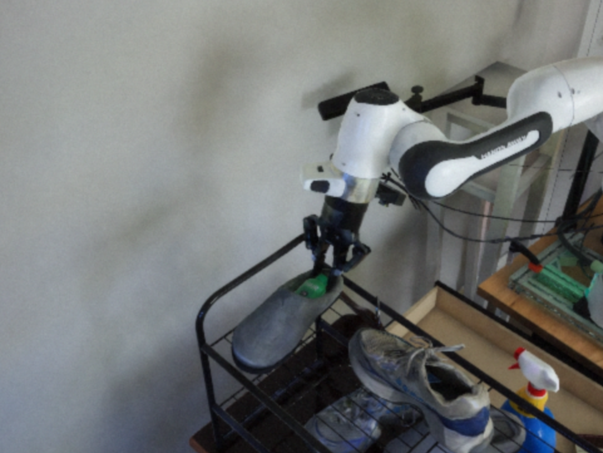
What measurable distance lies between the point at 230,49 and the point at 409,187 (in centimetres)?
49.5

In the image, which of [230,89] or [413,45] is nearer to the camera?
[230,89]

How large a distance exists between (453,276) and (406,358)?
1.585 meters

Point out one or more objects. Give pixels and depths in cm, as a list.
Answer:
- grey slipper (267, 335): 124.2 cm
- sneaker (394, 365): 118.3 cm

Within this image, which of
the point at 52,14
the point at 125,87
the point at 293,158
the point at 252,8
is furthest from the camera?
the point at 293,158

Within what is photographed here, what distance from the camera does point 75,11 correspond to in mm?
1185

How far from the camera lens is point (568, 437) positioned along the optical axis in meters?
1.156

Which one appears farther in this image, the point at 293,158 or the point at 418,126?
the point at 293,158

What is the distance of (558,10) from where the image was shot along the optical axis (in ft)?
7.590

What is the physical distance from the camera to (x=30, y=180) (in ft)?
4.184

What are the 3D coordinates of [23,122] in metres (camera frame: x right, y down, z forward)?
(-0.446, -0.167, 1.213)

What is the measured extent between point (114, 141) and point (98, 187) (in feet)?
0.305

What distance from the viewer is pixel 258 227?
1779 millimetres

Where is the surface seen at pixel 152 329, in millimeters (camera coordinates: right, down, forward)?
(-332, 229, 1684)

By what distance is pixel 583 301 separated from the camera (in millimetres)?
1810

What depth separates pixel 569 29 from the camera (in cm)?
242.9

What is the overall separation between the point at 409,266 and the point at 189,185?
3.531 ft

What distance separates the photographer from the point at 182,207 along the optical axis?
5.134 ft
